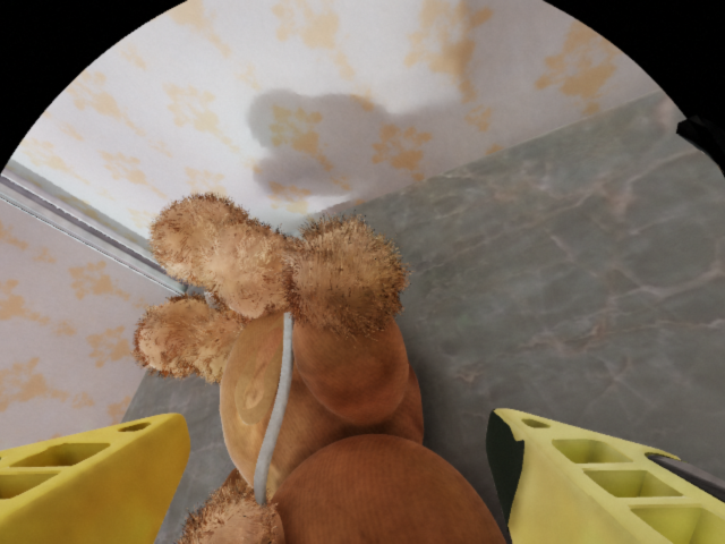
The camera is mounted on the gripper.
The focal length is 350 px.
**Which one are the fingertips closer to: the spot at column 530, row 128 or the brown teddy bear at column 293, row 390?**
the brown teddy bear

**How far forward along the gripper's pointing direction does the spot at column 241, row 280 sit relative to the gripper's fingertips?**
~11.8 cm

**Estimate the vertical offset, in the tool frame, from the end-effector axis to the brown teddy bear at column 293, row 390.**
3.9 cm down

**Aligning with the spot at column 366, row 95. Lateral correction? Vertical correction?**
1.0 cm to the right and 11.7 cm up

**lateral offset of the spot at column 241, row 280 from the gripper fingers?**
6.5 cm to the left

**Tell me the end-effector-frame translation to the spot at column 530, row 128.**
14.3 cm to the right, 9.2 cm up and 22.6 cm forward

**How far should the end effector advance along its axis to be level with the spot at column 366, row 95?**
~23.3 cm

